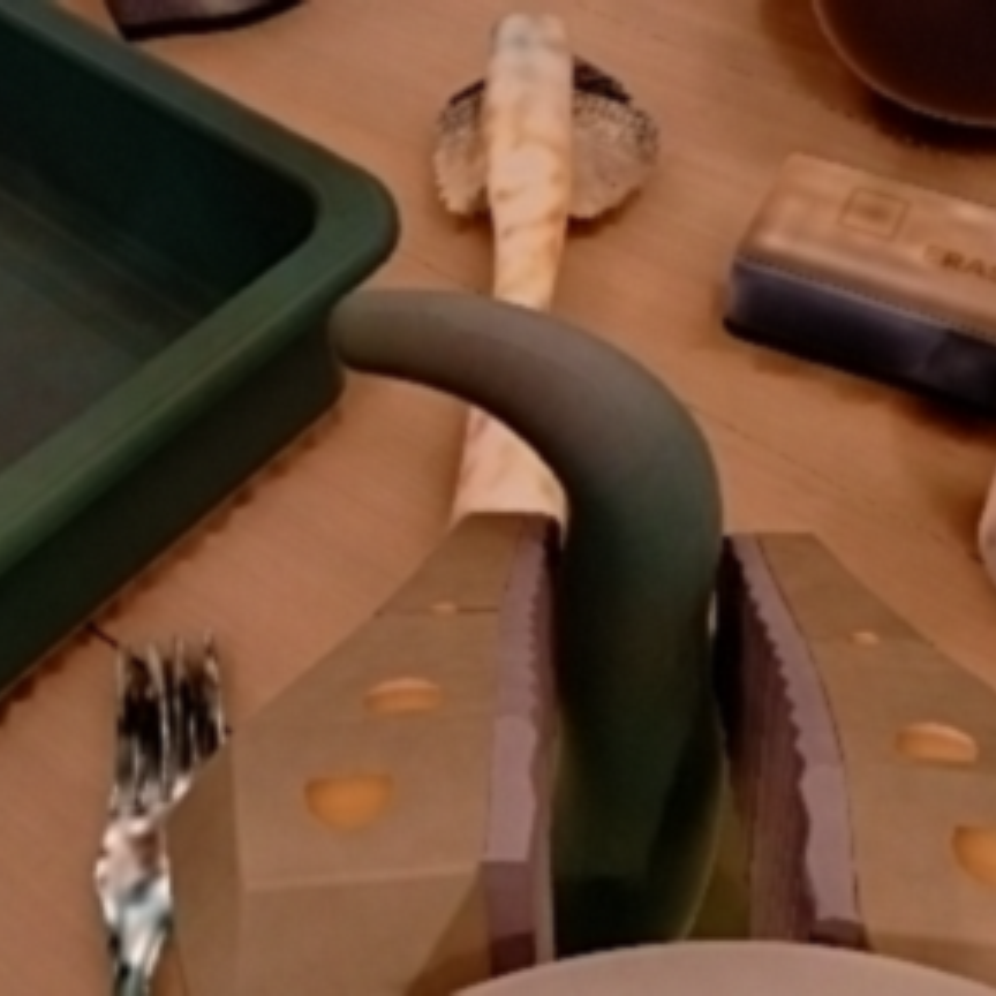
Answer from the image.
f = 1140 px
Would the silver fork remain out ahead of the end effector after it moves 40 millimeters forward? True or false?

false

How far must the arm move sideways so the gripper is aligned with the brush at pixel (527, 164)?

left 29 millimeters

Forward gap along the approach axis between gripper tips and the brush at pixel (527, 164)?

207 millimeters

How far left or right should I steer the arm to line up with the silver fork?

left 101 millimeters

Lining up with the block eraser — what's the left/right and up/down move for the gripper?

right 78 millimeters / up 22 millimeters

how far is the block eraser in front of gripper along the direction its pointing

170 millimeters

